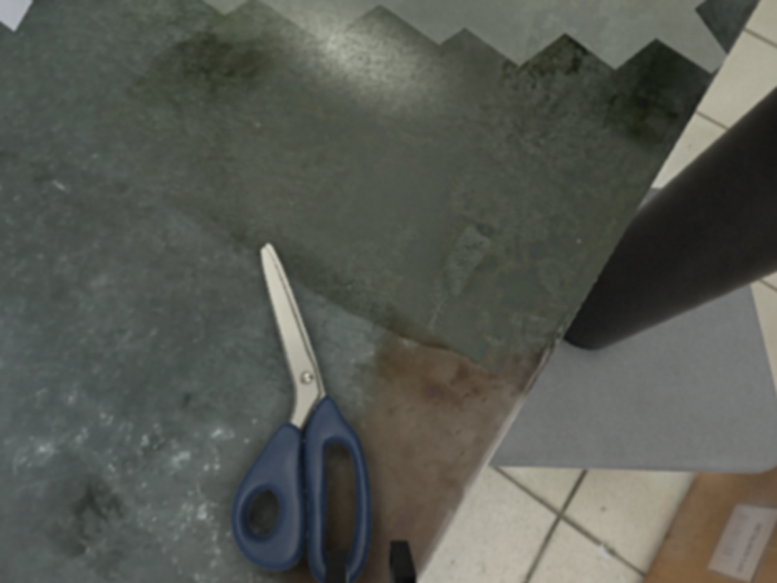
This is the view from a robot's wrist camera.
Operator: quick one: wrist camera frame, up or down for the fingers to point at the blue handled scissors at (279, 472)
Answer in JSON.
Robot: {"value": "up"}
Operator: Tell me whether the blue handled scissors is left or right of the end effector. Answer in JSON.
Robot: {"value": "left"}
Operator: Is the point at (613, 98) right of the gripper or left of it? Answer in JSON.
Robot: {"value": "right"}
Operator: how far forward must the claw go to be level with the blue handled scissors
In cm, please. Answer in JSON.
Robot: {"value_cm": 4.3}
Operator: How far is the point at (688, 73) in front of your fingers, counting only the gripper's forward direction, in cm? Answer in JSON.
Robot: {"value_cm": 17.4}
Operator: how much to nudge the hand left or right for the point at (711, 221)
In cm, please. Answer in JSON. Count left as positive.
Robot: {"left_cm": -30.7}
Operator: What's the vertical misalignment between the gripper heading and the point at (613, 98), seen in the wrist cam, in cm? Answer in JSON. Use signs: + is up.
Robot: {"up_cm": 21.7}
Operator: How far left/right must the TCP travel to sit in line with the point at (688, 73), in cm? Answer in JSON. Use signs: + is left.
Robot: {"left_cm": -23.0}
